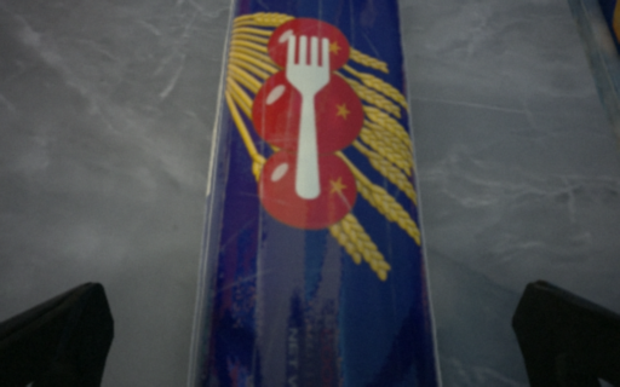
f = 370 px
Operator: I'd like to know which is nearer the camera: the point at <466, 311> or the point at <212, 310>.
Robot: The point at <212, 310>.
Operator: I'd like to know which is nearer the camera: the point at <172, 213> or the point at <69, 81>.
Robot: The point at <172, 213>.
Operator: I'd like to know which is nearer the camera: the point at <216, 125> or the point at <304, 244>.
Robot: The point at <304, 244>.
Operator: Camera-to-point at <263, 34> range? A rough figure will do. Write numbers in words.
Robot: Thirteen centimetres.
Operator: Give the 3D distance separating the point at <304, 244> and the point at <172, 213>. A rough figure will do. Write numbers in words.
Robot: Seven centimetres.
